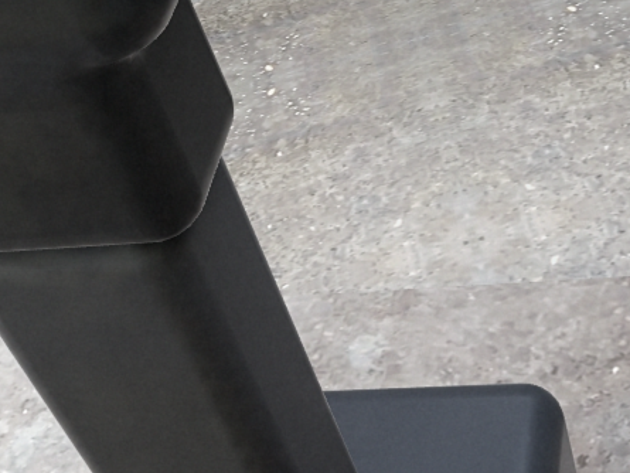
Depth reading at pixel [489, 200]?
Approximately 6.7 feet
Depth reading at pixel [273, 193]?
Approximately 7.3 feet
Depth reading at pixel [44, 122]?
Approximately 2.4 feet
